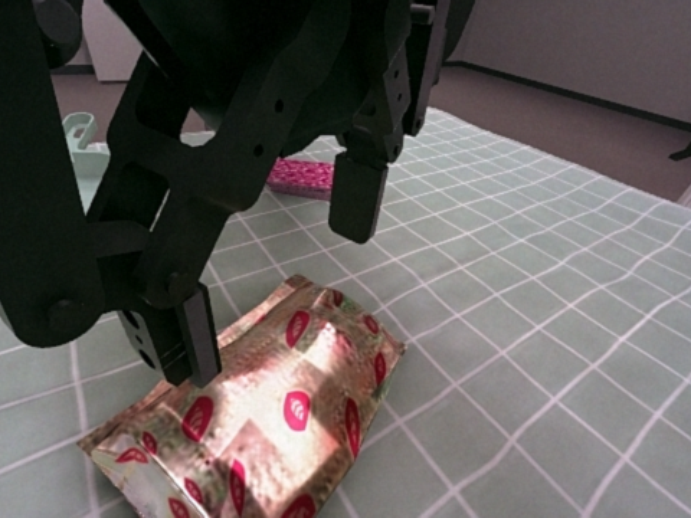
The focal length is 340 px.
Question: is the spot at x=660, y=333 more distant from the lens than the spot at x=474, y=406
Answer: Yes.

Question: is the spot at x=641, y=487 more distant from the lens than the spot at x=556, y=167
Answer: No.

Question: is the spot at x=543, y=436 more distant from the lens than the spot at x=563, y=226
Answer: No.

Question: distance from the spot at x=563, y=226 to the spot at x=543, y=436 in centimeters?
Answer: 27

